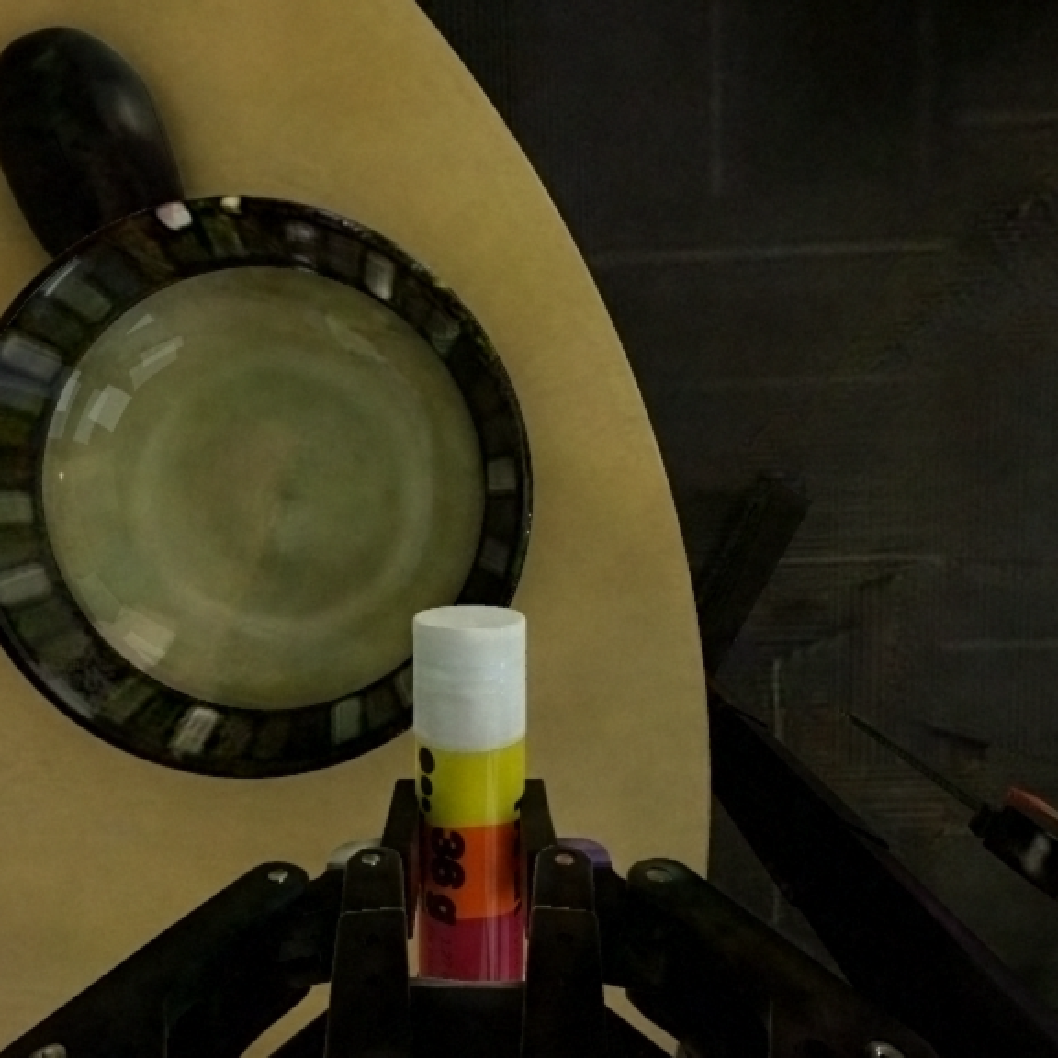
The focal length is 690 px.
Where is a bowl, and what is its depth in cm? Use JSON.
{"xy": [250, 493], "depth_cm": 29.0}
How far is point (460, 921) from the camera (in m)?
0.170
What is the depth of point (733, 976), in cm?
11.8
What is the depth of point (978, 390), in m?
0.990
